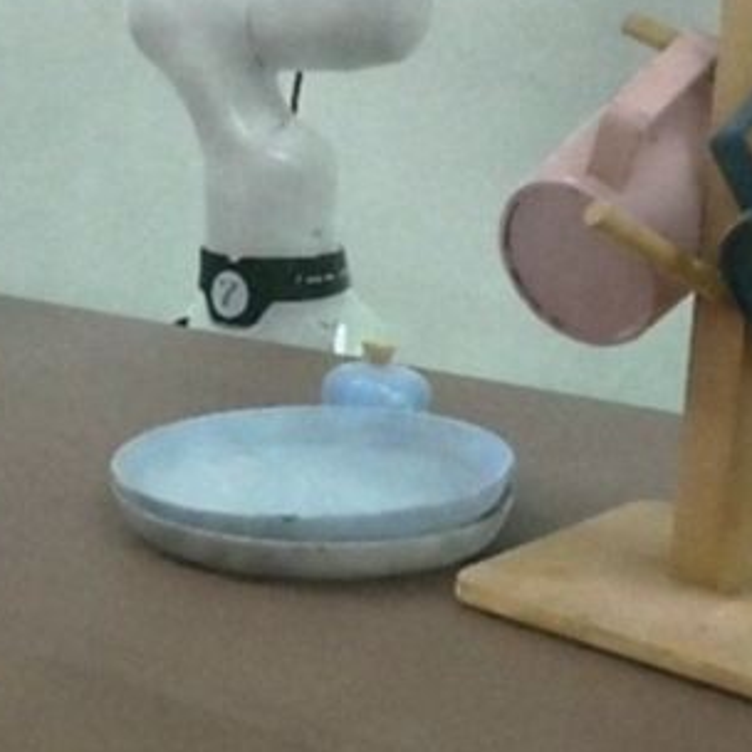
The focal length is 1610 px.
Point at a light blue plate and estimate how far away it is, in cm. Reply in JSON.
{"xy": [303, 495], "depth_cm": 73.7}
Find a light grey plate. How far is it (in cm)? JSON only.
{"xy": [270, 560], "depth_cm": 66.6}
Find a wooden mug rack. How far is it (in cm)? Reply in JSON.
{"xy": [748, 624], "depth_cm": 61.1}
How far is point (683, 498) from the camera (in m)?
0.645
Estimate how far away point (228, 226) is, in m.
1.266
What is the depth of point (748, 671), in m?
0.568
